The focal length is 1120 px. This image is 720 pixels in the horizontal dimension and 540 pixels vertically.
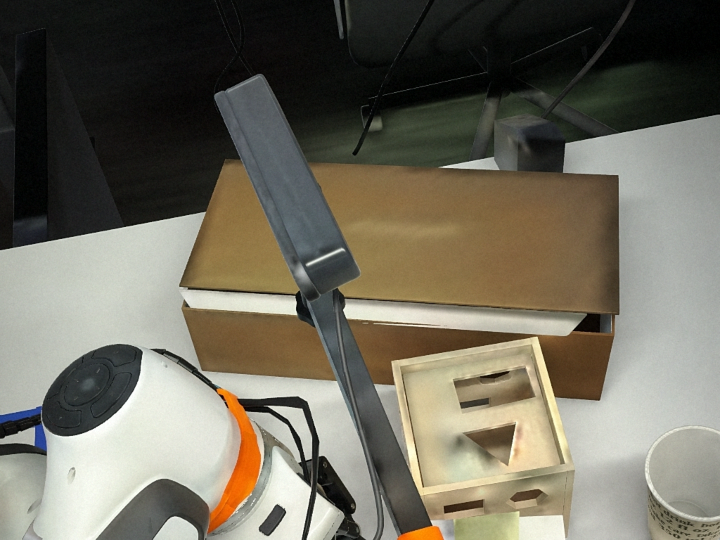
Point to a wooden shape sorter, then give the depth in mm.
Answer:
[437,433], 1002 mm

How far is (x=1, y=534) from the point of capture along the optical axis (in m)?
0.69

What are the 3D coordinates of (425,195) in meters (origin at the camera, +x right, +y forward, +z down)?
(0.069, 1.172, -0.079)

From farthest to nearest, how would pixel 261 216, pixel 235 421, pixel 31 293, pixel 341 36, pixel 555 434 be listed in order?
1. pixel 341 36
2. pixel 31 293
3. pixel 261 216
4. pixel 555 434
5. pixel 235 421

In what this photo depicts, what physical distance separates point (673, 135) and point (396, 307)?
0.49 meters

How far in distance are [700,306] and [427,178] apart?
0.33m

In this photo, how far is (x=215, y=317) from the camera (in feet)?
3.71

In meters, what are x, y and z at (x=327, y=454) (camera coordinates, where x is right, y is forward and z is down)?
(-0.033, 1.144, 0.189)

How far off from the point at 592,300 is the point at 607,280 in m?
0.03

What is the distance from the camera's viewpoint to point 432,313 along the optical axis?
3.521 feet

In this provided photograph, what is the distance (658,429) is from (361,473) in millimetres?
302

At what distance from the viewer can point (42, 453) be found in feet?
2.48

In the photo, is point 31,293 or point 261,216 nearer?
point 261,216

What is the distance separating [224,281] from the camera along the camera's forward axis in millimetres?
1108

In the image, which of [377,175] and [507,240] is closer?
[507,240]

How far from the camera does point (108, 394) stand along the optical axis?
657 millimetres

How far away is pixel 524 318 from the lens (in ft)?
3.47

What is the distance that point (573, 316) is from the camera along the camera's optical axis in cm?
104.5
